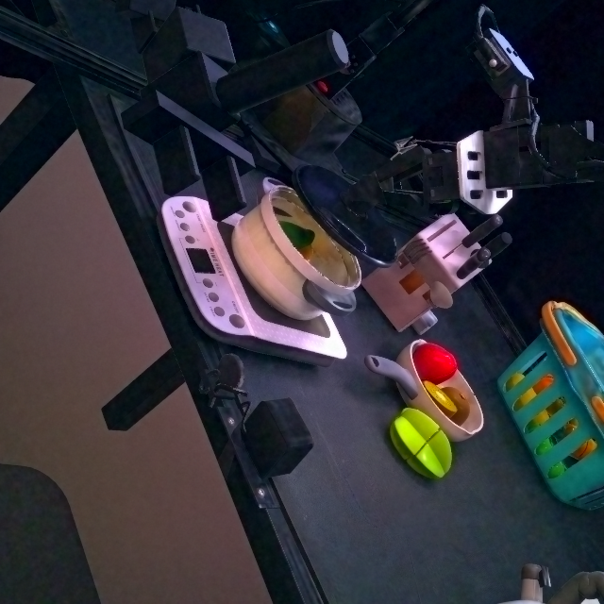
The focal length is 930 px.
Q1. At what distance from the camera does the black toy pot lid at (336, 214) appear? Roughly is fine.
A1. ~77 cm

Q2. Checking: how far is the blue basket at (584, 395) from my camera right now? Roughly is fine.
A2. ~109 cm

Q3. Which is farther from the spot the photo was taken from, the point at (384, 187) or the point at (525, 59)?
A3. the point at (525, 59)

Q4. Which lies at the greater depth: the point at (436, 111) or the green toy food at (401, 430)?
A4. the point at (436, 111)

